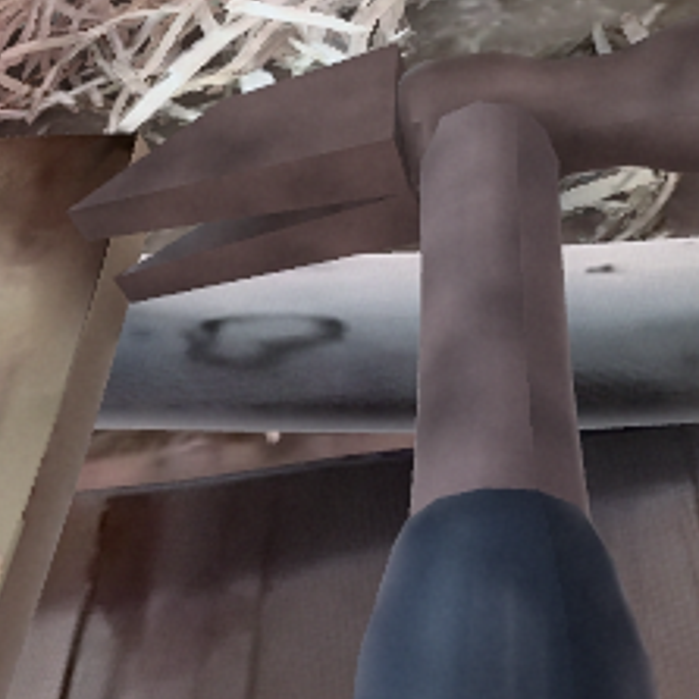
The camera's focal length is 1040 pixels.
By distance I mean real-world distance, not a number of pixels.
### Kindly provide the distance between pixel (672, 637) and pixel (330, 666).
3 inches

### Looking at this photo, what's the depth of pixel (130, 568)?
10 inches

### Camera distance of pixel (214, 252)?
7 inches

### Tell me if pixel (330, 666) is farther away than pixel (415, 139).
Yes

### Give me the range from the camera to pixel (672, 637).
8 inches

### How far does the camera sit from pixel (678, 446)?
9 inches

